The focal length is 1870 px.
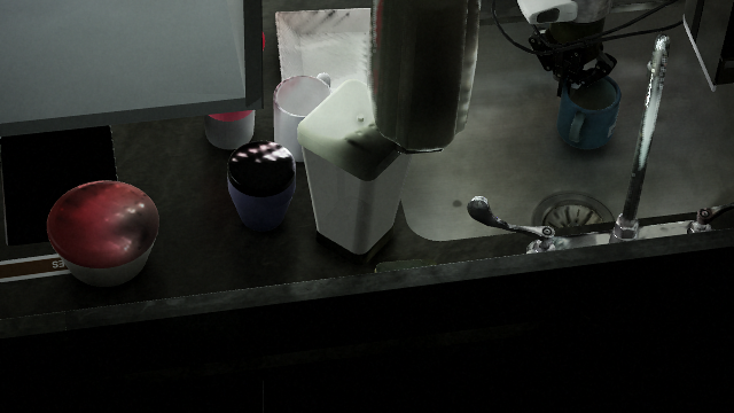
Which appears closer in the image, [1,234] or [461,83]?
[461,83]

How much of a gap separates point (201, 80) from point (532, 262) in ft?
1.77

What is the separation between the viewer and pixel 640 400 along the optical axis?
2546 mm

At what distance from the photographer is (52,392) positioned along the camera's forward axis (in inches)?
87.33

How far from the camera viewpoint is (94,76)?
189.9 cm

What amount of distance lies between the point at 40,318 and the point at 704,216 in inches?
32.71

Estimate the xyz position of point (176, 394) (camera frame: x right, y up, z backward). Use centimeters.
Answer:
(-23.9, -23.5, -234.0)

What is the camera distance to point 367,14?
8.655ft

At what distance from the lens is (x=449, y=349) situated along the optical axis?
2296mm

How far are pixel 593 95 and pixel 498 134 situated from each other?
14.9cm

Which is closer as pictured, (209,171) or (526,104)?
(209,171)

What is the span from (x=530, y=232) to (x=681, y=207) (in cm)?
40.2

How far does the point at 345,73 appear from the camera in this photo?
8.456 ft

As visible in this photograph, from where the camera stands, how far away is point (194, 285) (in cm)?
233.3

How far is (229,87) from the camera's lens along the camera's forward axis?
1894mm

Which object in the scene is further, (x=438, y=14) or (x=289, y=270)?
(x=289, y=270)

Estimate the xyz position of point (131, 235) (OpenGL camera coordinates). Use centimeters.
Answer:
(-28.7, -3.6, -227.9)
